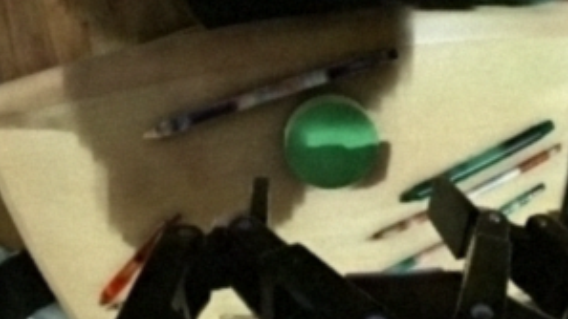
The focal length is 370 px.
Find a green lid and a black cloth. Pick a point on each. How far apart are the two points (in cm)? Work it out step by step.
Green lid: pixel (339, 149), depth ≈ 23.0 cm
Black cloth: pixel (21, 285), depth ≈ 59.9 cm
Gap across the image ≈ 67.8 cm
Depth gap = 59.9 - 23.0 = 36.9 cm
Distance = √(gap across the image² + depth gap²) = √(67.8² + 36.9²) = 77.2 cm
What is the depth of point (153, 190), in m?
0.26
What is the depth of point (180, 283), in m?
0.09
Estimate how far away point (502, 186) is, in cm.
26.4
